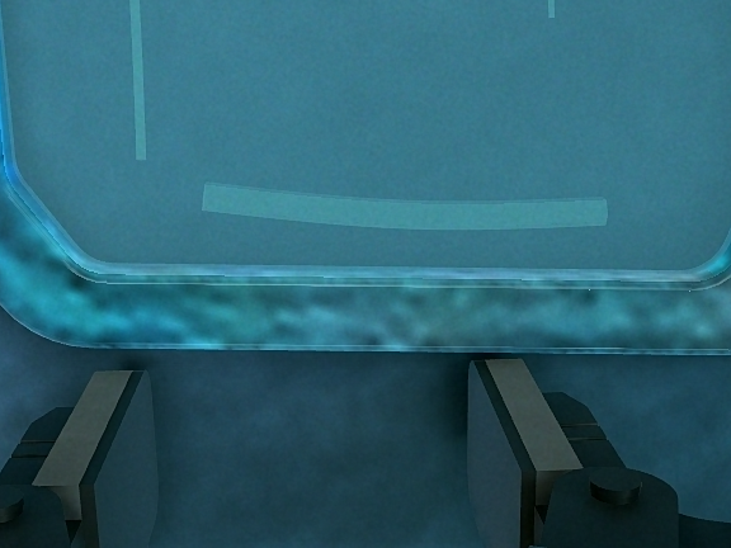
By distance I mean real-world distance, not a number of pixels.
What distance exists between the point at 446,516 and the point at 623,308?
41 millimetres

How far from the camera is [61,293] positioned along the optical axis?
0.146 metres

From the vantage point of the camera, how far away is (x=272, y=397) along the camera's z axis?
160 millimetres

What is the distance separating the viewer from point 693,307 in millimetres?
151

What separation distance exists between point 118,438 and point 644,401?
7.6 cm

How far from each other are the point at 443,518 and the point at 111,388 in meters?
0.054

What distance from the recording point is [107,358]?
15.7cm

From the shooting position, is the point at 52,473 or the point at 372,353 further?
the point at 372,353

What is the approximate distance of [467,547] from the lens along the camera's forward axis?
6.60 inches

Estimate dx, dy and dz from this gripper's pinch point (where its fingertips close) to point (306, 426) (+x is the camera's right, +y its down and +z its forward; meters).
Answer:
(-0.001, -0.001, 0.009)

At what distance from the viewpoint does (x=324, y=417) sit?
0.528 ft

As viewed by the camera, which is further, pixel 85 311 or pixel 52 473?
pixel 85 311

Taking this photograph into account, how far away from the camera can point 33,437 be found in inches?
5.45

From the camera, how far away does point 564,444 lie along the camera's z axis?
4.92 inches

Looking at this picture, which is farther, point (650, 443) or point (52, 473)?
point (650, 443)

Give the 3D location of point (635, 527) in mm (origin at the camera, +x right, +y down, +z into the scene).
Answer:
(25, 23, 105)

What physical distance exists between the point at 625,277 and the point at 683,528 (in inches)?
1.75

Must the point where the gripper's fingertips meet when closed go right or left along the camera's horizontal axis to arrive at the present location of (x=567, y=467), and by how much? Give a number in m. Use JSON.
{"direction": "right", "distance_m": 0.029}

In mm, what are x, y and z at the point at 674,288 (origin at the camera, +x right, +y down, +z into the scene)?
(41, 2, 150)

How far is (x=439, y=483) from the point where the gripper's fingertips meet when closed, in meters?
0.024

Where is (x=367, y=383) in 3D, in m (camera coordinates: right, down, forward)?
(0.000, 0.016, 0.160)

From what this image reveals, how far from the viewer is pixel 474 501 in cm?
15.4

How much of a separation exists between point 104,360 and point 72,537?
46mm

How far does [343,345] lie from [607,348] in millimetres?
35
